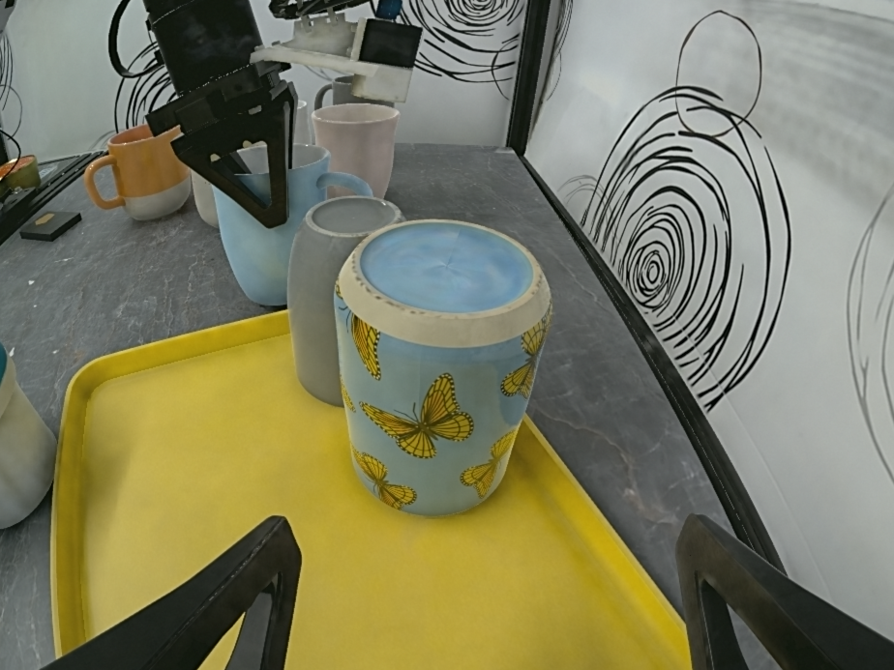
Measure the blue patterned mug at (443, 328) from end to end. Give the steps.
Real size ≈ 13.5 cm
Opposite edges: (443, 219), (443, 516)
Size in pixels = 516 - 219 = 297 px
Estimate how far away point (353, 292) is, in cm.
15.5
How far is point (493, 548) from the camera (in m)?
0.208
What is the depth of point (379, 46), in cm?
20.9
